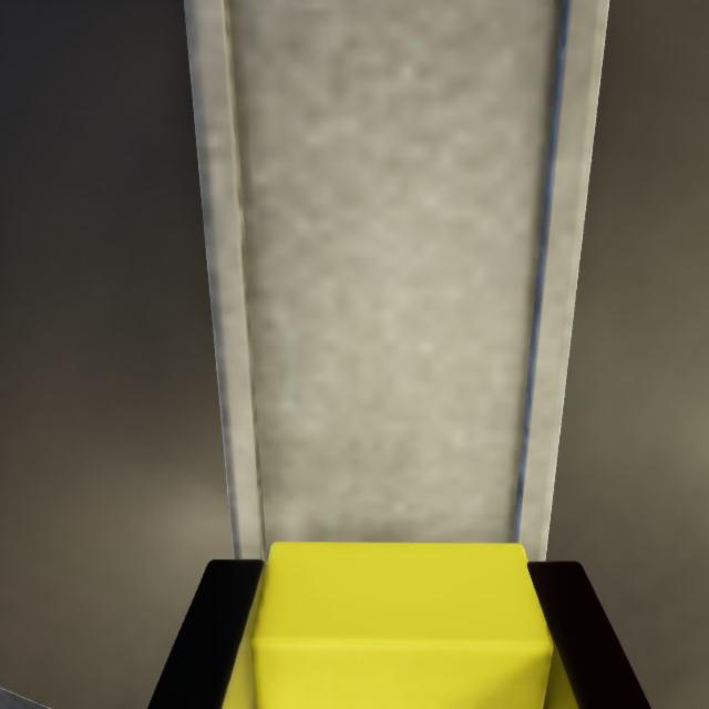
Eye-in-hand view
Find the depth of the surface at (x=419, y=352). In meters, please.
0.092 m
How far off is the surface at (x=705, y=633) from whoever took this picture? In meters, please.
0.183 m
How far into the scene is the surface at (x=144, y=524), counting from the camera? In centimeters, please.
16.9 cm
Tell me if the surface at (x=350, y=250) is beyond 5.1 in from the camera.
No
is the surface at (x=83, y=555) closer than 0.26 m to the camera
Yes
